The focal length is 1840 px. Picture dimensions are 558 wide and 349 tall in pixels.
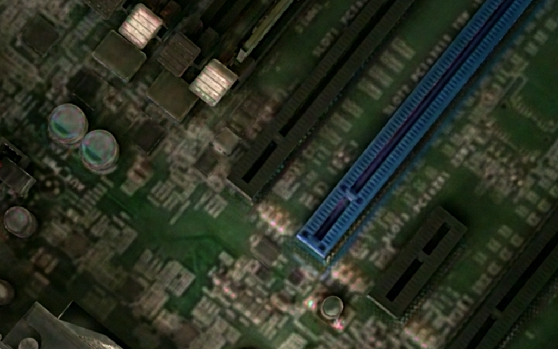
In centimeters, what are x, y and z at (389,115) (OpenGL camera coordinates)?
(2.5, 1.3, -41.4)

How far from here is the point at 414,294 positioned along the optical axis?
39.9 centimetres

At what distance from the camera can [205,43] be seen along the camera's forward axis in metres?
0.401

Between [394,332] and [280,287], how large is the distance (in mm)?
27

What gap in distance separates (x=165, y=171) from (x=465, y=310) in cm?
7.4

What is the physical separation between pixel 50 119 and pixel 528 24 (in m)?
0.110

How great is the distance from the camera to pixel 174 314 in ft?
1.340

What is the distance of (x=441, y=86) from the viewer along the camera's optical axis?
1.350 ft

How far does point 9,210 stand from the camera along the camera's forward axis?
40.0 cm

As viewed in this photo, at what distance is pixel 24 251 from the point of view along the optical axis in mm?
410

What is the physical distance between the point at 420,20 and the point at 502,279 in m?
0.061

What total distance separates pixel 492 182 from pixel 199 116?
0.221ft

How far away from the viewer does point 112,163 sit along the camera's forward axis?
1.340 feet

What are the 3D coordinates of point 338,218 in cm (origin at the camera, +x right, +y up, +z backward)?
(1.3, -1.0, -40.0)

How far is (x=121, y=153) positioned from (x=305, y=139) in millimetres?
42

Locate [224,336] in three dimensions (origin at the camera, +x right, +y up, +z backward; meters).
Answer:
(-0.012, -0.036, -0.408)

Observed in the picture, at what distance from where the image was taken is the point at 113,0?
39.7 centimetres

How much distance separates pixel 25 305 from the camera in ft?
1.340
